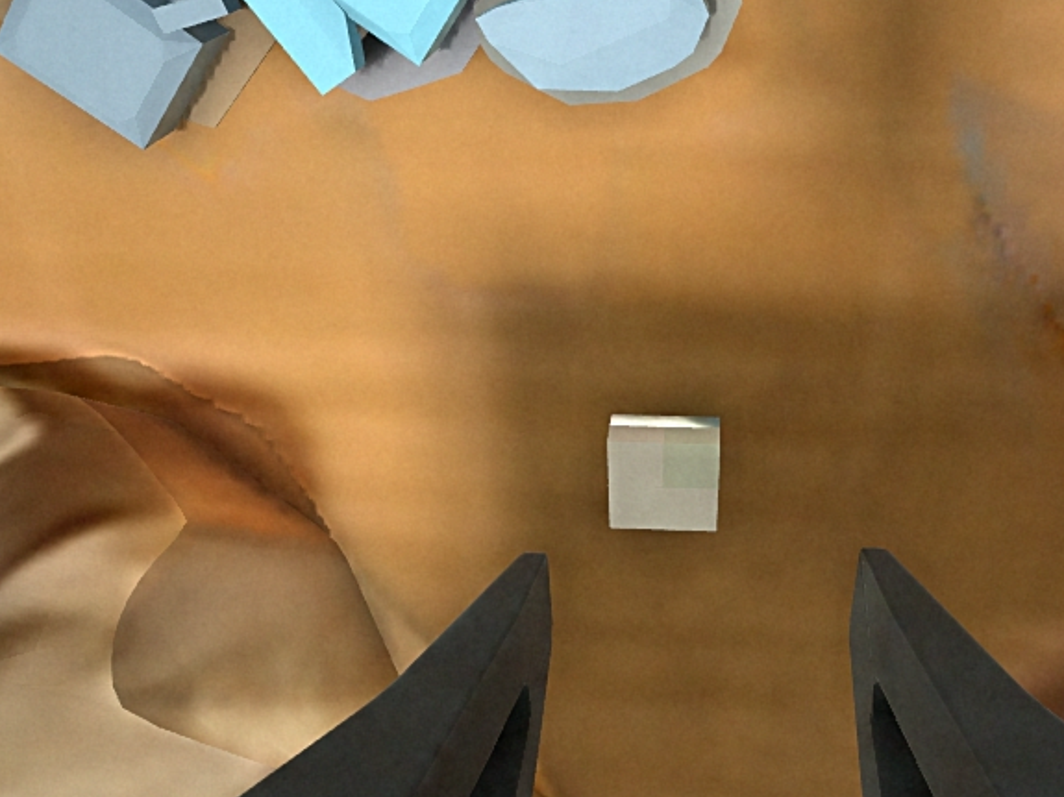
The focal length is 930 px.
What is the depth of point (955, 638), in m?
0.083
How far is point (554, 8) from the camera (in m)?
0.095
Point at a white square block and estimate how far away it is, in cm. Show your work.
Position in the image: (665, 453)
Edges: (661, 528), (664, 416)
Apparent size = √((664 − 661)² + (528 − 416)²) = 112 px
True size ≈ 1.6 cm
Depth = focal length × true size / apparent size = 930 × 1.6 / 112 = 13.3 cm
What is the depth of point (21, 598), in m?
0.104
